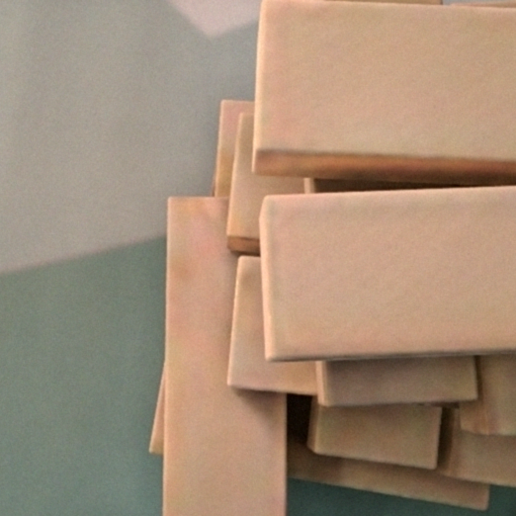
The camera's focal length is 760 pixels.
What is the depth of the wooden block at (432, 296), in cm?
11.3
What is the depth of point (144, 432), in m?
0.198
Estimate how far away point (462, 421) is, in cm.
13.7
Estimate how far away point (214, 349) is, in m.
0.155
